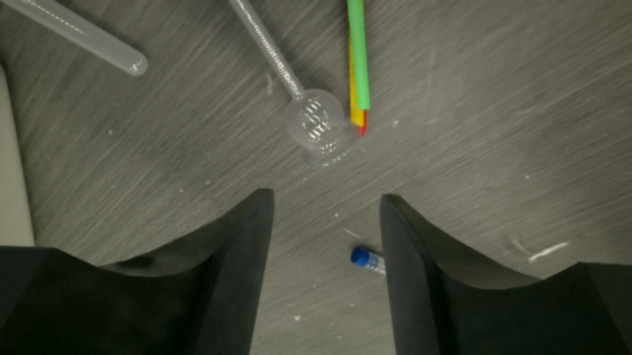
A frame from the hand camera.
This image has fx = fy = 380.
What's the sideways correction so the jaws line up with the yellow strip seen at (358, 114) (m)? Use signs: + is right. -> 0.016
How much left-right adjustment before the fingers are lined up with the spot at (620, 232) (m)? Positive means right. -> 0.213
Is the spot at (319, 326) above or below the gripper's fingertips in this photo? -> Below.
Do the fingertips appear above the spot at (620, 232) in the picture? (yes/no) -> Yes.
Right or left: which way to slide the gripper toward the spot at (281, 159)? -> left
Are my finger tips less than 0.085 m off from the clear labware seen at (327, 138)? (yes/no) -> Yes.
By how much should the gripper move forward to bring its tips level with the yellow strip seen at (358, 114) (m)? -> 0.067
